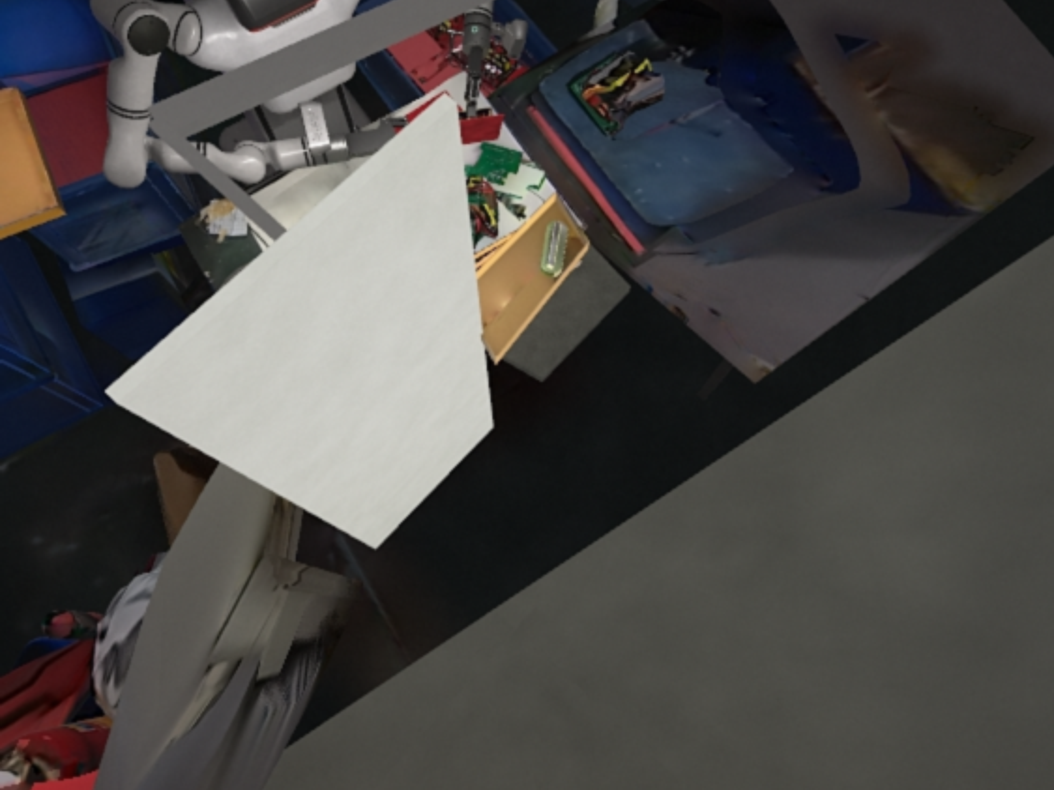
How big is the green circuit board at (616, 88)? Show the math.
Actual size ≈ 18.7 cm
Edges: (584, 114), (649, 64)
Apparent size = √((649 - 584)² + (114 - 64)²) = 82 px
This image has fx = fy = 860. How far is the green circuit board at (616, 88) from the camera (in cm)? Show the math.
Distance = focal length · actual size / apparent size = 860 · 18.7 / 82 = 196.1 cm
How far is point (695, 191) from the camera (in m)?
2.028
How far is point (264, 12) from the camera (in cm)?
143.0
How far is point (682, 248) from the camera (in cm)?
205.3
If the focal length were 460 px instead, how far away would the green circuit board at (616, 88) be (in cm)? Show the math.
Distance = focal length · actual size / apparent size = 460 · 18.7 / 82 = 104.9 cm
